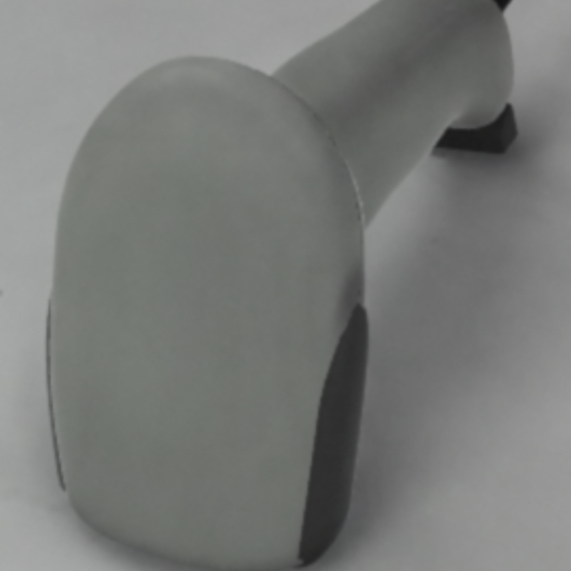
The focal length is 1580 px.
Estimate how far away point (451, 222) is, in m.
0.387
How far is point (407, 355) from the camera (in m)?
0.350
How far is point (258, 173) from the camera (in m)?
0.286
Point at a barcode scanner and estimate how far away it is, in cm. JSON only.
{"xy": [205, 209], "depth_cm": 28.9}
